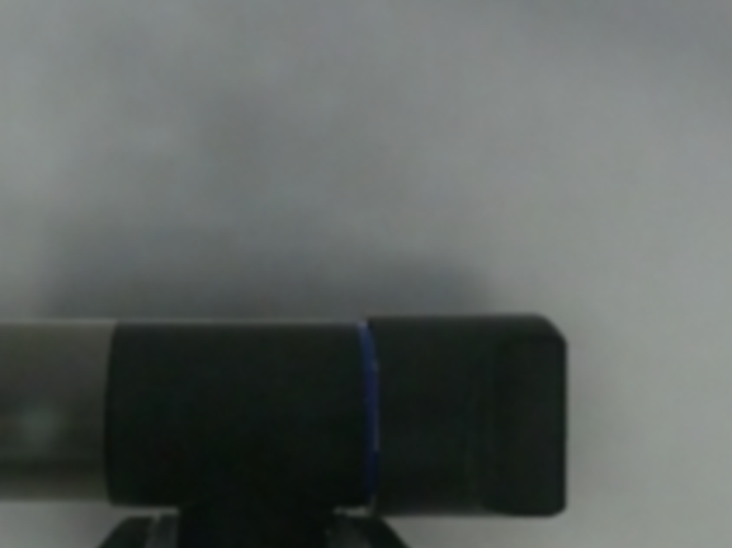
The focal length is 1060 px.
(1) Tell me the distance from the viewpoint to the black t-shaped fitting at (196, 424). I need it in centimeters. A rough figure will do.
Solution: Roughly 13 centimeters.
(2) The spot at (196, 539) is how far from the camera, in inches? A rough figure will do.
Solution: Approximately 5 inches.
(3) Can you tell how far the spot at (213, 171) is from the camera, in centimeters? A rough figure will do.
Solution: Maybe 17 centimeters.
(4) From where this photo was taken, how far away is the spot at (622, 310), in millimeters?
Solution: It's 177 millimeters away.
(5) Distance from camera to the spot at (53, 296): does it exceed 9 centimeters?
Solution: yes
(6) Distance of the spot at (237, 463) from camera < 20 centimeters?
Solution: yes
